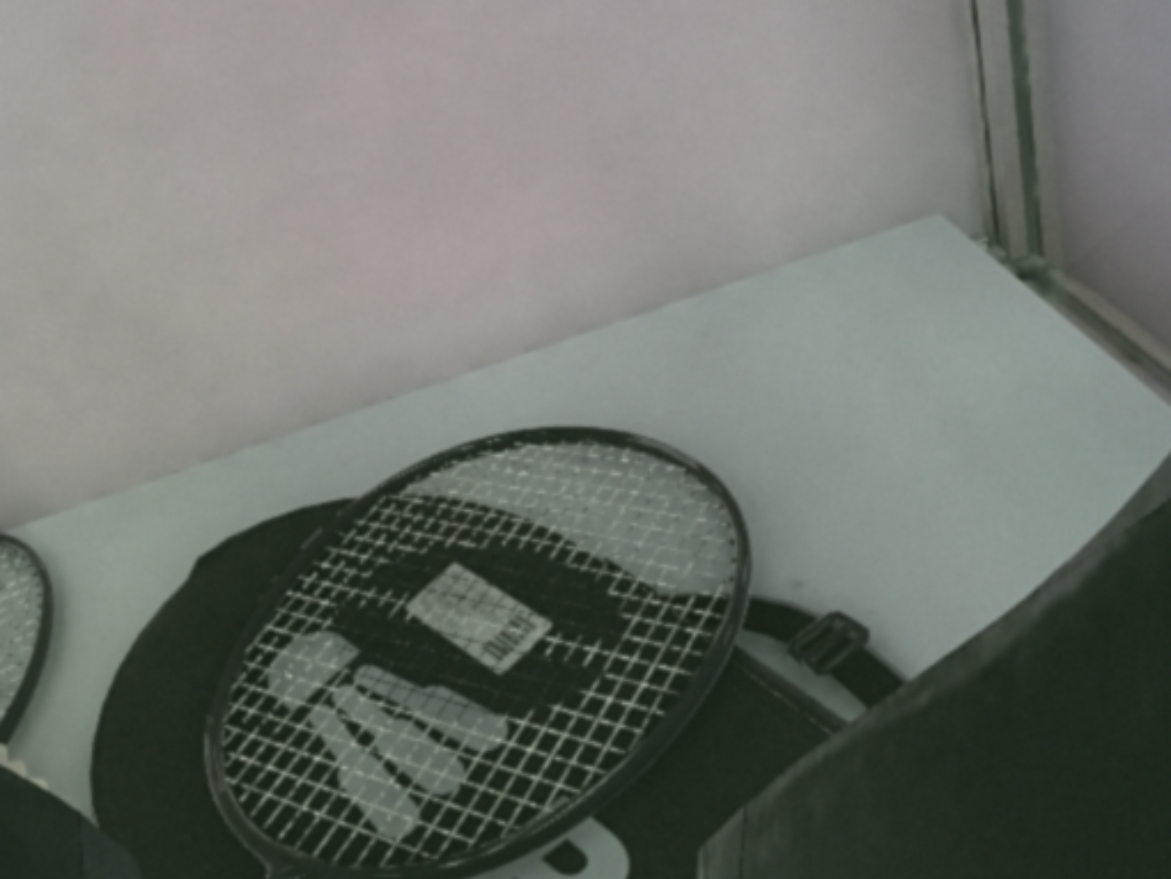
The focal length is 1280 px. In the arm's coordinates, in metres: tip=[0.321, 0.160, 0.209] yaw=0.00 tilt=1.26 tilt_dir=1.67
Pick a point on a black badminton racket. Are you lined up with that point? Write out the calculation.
Black badminton racket: pixel (503, 850)
Spot straight below the gripper: below the image
Offset right in the image: about -0.059 m
Offset up in the image: about 0.207 m
Image right, in the arm's axes = (cos(yaw), sin(yaw)) = (cos(0.00), sin(0.00)) = (1.000, 0.000)
Image up, in the arm's axes = (-sin(yaw), cos(yaw)) = (0.000, 1.000)
Move = offset right * image right + offset up * image up = -0.059 * (1.000, 0.000) + 0.207 * (0.000, 1.000) = (-0.059, 0.207) m
New position = tip + move = (0.321, 0.160) + (-0.059, 0.207) = (0.262, 0.367) m
Length of the move = sqrt((-0.059)^2 + 0.207^2) = 0.215 m
Lined up (within 0.02 m)? 0.215 >= 0.02, so no
